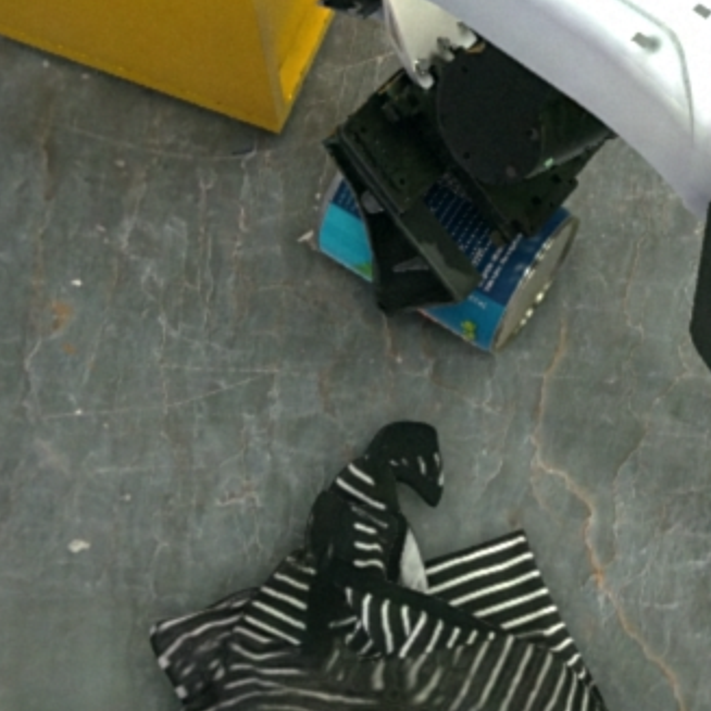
The distance from the camera to the spot at [72, 322] is 0.93 m.
A string stretched from the spot at [146, 496] to the spot at [72, 322] would measure 0.11 m.
The estimated depth of the spot at [146, 496] from the camera is 0.90 m.
The camera is separated from the spot at [596, 490] by 0.89 m.
From where the picture was taken, the spot at [342, 301] is about 0.92 m away.
Measured from the camera, the spot at [98, 44] is 0.94 m away.
distance from the spot at [1, 566] to the spot at [98, 44] is roughly 0.29 m
